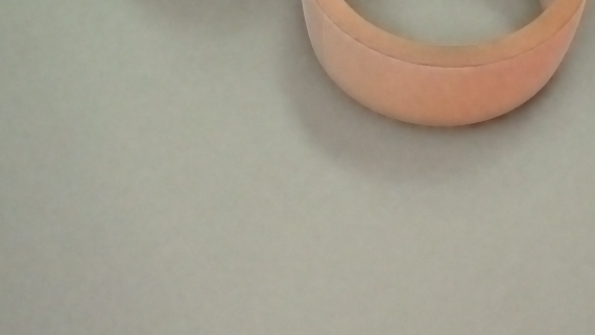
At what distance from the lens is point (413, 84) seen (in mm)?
99

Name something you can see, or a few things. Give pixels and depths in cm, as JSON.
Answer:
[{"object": "light tan ring", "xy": [376, 62], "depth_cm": 9.8}]

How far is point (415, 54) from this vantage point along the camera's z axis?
9.6 cm

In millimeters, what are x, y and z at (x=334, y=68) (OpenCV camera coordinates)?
(5, -15, 108)

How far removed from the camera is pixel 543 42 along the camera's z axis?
0.313 feet

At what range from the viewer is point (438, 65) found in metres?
0.095

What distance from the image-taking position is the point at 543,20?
0.317 feet

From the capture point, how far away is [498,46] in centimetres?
9.5

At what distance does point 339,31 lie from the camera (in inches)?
3.90

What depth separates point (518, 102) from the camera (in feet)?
0.349
